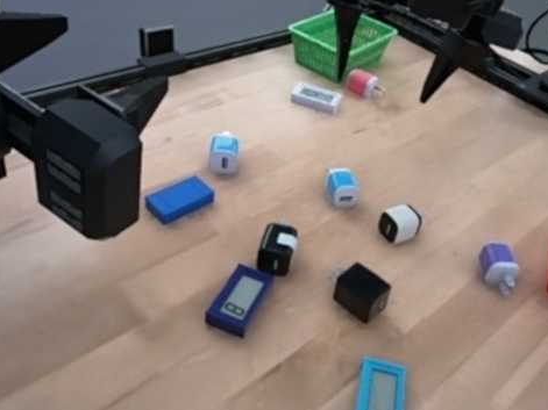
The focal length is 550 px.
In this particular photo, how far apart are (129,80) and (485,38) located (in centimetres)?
45.0

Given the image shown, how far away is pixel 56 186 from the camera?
0.258 meters

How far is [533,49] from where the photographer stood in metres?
0.975

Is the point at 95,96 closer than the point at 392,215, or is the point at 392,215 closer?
the point at 95,96

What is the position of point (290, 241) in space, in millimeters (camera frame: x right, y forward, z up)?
(15, 493, -32)

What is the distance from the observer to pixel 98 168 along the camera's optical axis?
239mm

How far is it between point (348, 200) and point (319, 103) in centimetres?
19.3

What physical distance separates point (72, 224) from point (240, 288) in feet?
0.739

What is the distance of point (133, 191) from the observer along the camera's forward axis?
10.47 inches

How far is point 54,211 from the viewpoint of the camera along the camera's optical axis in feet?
0.888

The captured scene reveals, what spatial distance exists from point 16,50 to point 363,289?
0.303m

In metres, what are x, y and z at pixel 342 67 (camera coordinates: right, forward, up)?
(0.062, 0.491, 0.123)

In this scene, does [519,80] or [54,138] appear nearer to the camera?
[54,138]

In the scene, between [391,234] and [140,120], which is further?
[391,234]

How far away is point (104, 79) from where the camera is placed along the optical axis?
0.692m

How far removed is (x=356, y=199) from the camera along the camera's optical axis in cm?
58.1

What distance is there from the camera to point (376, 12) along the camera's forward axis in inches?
38.13
